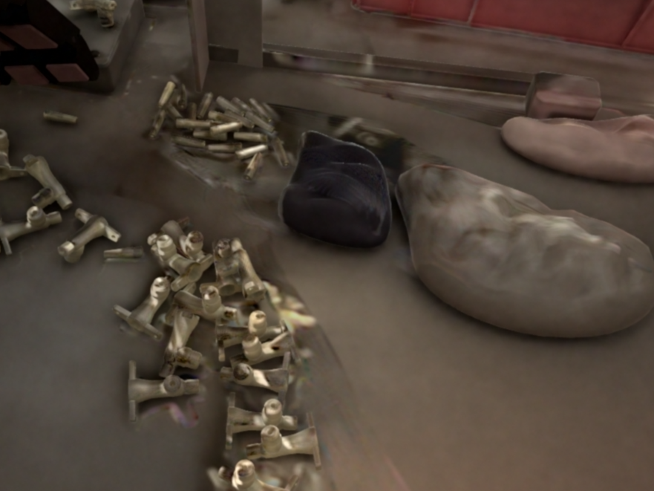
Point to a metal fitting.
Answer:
[136,394]

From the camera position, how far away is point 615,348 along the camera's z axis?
0.45 metres

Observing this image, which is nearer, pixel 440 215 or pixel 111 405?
pixel 111 405

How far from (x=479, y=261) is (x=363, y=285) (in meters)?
0.08

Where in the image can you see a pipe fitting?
(53, 192)

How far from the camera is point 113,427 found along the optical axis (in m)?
0.40

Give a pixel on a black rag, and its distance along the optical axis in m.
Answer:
(358,209), 0.467 m

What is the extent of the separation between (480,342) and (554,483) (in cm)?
9.5

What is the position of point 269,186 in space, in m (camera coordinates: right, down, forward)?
(-0.044, -0.045, 0.508)

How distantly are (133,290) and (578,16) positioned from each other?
44.8 centimetres

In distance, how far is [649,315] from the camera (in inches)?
18.39

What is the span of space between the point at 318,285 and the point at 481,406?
13.2cm

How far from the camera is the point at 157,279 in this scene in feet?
1.41

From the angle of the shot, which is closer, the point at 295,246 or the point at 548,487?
the point at 548,487

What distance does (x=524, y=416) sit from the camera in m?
0.42

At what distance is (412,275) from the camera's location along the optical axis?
47.2 centimetres

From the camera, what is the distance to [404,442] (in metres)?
0.41

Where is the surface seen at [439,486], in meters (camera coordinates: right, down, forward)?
(0.065, 0.139, 0.394)

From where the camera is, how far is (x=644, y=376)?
1.448 feet
